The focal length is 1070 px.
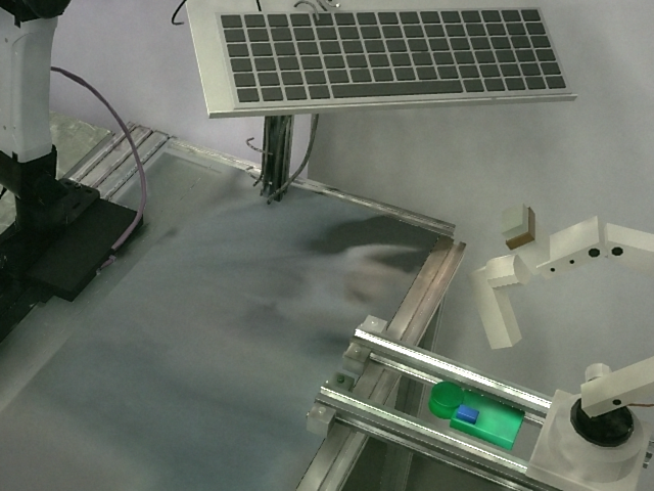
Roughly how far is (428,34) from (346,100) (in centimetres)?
15.8

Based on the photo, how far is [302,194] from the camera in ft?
5.310

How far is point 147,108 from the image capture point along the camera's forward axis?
1705mm

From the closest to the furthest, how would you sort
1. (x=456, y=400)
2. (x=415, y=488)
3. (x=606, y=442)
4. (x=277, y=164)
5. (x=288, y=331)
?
(x=606, y=442) → (x=456, y=400) → (x=288, y=331) → (x=277, y=164) → (x=415, y=488)

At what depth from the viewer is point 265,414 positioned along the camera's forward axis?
1.302 metres

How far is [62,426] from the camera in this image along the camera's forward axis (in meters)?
1.257

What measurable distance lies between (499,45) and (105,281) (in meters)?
0.603

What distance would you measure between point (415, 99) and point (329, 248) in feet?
1.072

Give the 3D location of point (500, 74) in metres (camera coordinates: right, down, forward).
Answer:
(0.215, -0.213, 1.331)

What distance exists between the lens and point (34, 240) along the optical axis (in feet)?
4.762

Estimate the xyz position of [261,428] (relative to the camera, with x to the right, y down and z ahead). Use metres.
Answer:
(-0.079, 0.219, 1.286)

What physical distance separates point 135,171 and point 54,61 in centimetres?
24.9

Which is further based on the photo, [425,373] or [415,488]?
[415,488]

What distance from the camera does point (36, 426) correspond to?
1.253 metres

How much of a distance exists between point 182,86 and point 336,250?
0.365 metres

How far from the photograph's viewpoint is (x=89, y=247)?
145.8 centimetres

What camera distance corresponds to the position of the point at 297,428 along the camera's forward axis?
1292 millimetres

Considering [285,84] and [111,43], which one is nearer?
[285,84]

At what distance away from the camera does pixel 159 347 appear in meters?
1.363

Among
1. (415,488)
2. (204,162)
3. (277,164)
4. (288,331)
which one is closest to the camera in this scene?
(288,331)

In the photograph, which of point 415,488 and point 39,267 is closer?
point 39,267

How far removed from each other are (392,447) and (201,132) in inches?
24.53

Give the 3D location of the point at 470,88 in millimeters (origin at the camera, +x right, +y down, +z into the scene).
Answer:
(176, -192, 1308)
